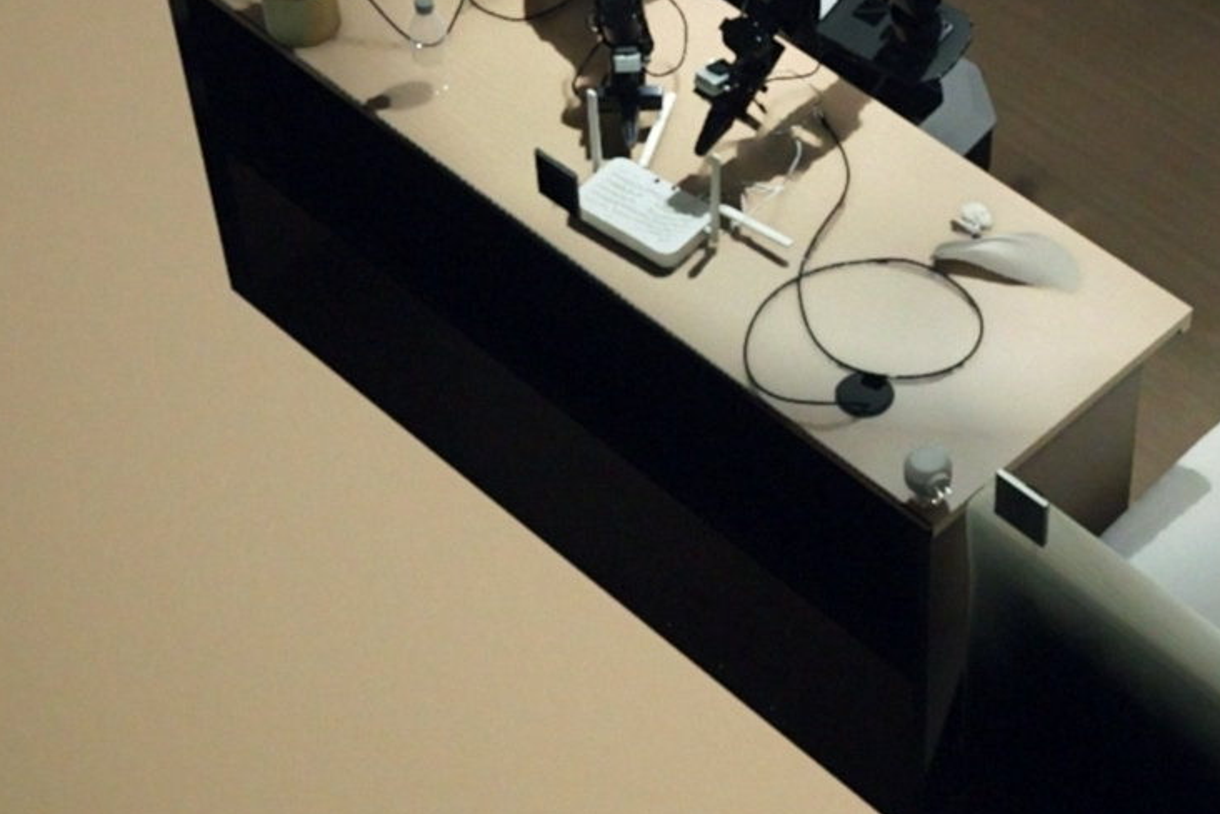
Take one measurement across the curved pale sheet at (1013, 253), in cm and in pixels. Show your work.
Physical span ~ 18.2 cm
Endpoints: (960, 240), (1079, 269)
Span in pixels = sqrt((1079 - 960)**2 + (269 - 240)**2) = 122 px
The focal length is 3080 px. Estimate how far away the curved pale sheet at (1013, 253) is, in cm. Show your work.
Depth = focal length * physical span / span in pixels = 3080 * 18.2 / 122 = 459.5 cm
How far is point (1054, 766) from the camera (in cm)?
434.4
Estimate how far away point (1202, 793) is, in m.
4.089
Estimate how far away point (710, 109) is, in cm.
457.0
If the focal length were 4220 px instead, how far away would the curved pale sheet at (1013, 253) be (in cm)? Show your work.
Depth = focal length * physical span / span in pixels = 4220 * 18.2 / 122 = 629.5 cm
